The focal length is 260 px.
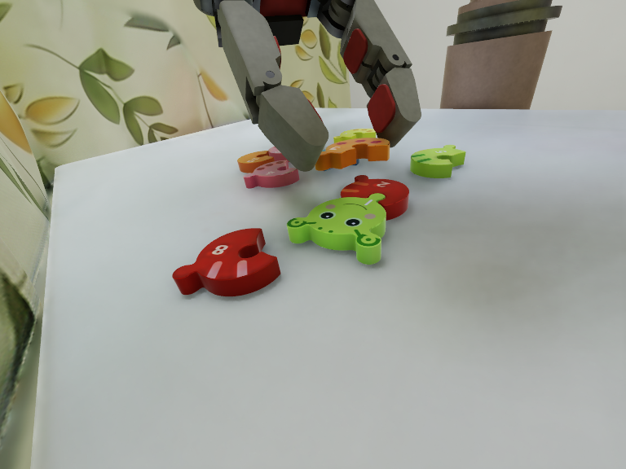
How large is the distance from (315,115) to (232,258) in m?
0.108

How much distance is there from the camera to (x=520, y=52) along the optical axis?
0.420 meters

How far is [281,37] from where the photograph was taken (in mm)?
256

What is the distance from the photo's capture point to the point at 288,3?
0.771 ft

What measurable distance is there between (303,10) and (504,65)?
37.9cm

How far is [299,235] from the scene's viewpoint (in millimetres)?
169

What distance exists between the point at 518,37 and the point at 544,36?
45 millimetres

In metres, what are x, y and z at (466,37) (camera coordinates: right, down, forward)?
(0.264, -0.340, 0.452)

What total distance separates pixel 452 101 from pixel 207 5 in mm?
461

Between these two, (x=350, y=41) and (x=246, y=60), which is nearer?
(x=246, y=60)

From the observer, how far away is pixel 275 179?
0.852 ft

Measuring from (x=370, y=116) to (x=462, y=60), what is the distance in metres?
0.375

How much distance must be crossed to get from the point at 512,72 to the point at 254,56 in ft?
1.556

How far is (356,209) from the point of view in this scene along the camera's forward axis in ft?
0.576

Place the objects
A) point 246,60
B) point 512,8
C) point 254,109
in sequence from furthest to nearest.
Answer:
point 512,8 → point 254,109 → point 246,60

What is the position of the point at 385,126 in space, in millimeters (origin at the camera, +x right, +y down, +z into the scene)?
(58, -87, 213)

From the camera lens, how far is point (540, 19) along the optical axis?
396mm

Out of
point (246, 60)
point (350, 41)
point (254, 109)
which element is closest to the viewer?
point (246, 60)

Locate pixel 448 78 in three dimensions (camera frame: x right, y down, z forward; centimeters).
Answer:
(25.8, -29.7, 50.0)

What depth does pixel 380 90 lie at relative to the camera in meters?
0.209

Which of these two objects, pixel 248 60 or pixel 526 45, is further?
pixel 526 45

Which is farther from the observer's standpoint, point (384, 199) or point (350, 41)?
point (350, 41)

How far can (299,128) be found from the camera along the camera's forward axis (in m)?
0.170
